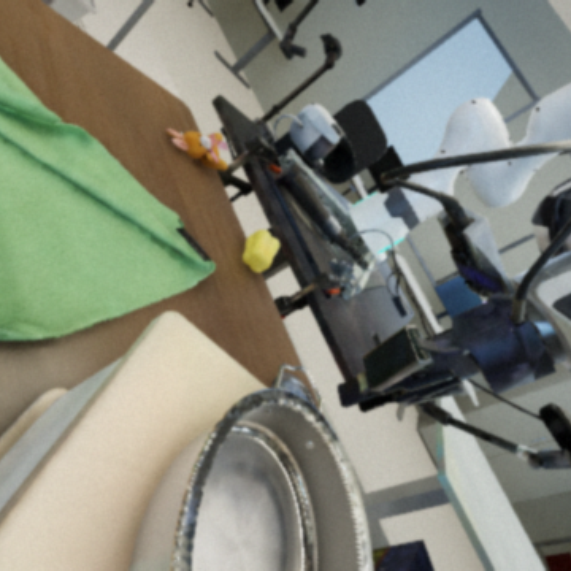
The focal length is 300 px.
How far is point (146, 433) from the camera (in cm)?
10.4
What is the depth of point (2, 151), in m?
0.215
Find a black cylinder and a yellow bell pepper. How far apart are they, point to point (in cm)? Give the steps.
Black cylinder: pixel (311, 206), depth ≈ 57.0 cm
Yellow bell pepper: pixel (267, 249), depth ≈ 42.3 cm
Gap in the image plane ≈ 11.5 cm
Depth gap = 57.0 − 42.3 = 14.7 cm
Distance = √(gap in the image plane² + depth gap²) = √(11.5² + 14.7²) = 18.7 cm
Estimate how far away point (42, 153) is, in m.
0.234
